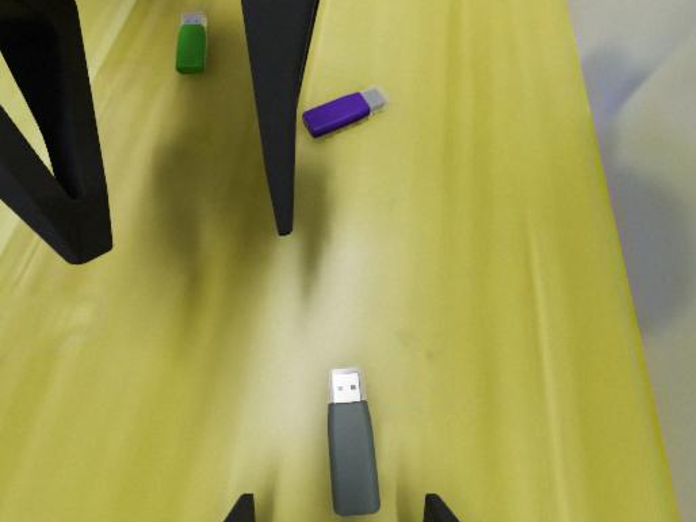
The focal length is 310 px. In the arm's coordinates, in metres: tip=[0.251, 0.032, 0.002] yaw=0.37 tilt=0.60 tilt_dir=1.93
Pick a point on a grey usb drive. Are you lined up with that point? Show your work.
Grey usb drive: at (363, 483)
Going straight down, the gripper lands at: (334, 468)
Error right in the picture ~ 0.011 m
Error up in the picture ~ -0.004 m
Picture right, in the arm's axes = (cos(yaw), sin(yaw)) = (cos(0.37), sin(0.37)) = (0.932, 0.362)
Picture up, in the arm's axes = (-sin(yaw), cos(yaw)) = (-0.362, 0.932)
Move = error right * picture right + error up * picture up = 0.011 * (0.932, 0.362) + (-0.004) * (-0.362, 0.932) = (0.012, 0.000) m
Target = tip + move = (0.251, 0.032) + (0.012, 0.000) = (0.263, 0.032) m
Distance to move = sqrt(0.012**2 + 0.000**2) = 0.012 m
Lined up (within 0.02 m)? 0.012 < 0.02, so yes
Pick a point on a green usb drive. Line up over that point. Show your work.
Green usb drive: at (186, 52)
Going straight down, the gripper lands at: (334, 468)
Error right in the picture ~ -0.095 m
Error up in the picture ~ 0.231 m
Picture right, in the arm's axes = (cos(yaw), sin(yaw)) = (cos(0.37), sin(0.37)) = (0.932, 0.362)
Picture up, in the arm's axes = (-sin(yaw), cos(yaw)) = (-0.362, 0.932)
Move = error right * picture right + error up * picture up = -0.095 * (0.932, 0.362) + 0.231 * (-0.362, 0.932) = (-0.172, 0.181) m
Target = tip + move = (0.251, 0.032) + (-0.172, 0.181) = (0.079, 0.213) m
Distance to move = sqrt((-0.172)**2 + 0.181**2) = 0.250 m
Lined up before the move (within 0.02 m)? 0.250 >= 0.02, so no
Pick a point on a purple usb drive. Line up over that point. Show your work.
Purple usb drive: at (348, 110)
Going straight down, the gripper lands at: (334, 468)
Error right in the picture ~ 0.011 m
Error up in the picture ~ 0.182 m
Picture right, in the arm's axes = (cos(yaw), sin(yaw)) = (cos(0.37), sin(0.37)) = (0.932, 0.362)
Picture up, in the arm's axes = (-sin(yaw), cos(yaw)) = (-0.362, 0.932)
Move = error right * picture right + error up * picture up = 0.011 * (0.932, 0.362) + 0.182 * (-0.362, 0.932) = (-0.056, 0.174) m
Target = tip + move = (0.251, 0.032) + (-0.056, 0.174) = (0.195, 0.206) m
Distance to move = sqrt((-0.056)**2 + 0.174**2) = 0.183 m
Lined up before the move (within 0.02 m)? 0.183 >= 0.02, so no
